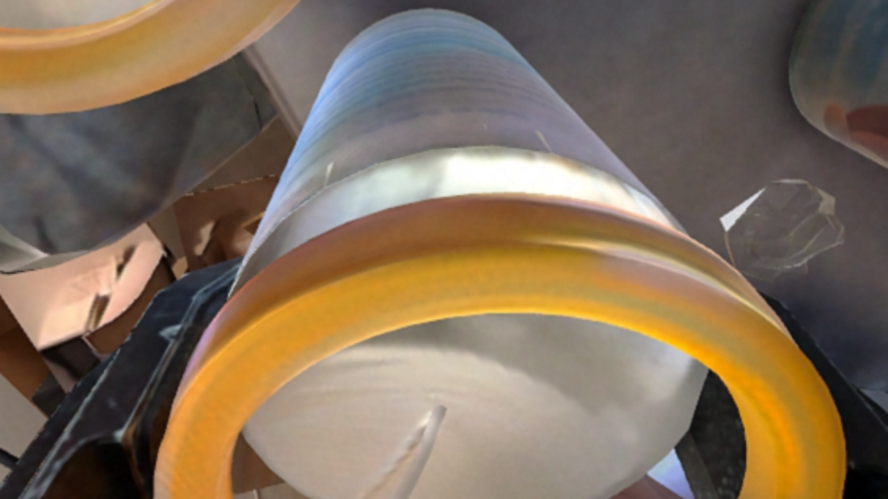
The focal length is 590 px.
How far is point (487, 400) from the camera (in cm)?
8.6
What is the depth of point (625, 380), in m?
0.083
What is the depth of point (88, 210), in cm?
29.3
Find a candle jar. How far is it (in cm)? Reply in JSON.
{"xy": [528, 428], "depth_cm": 8.8}
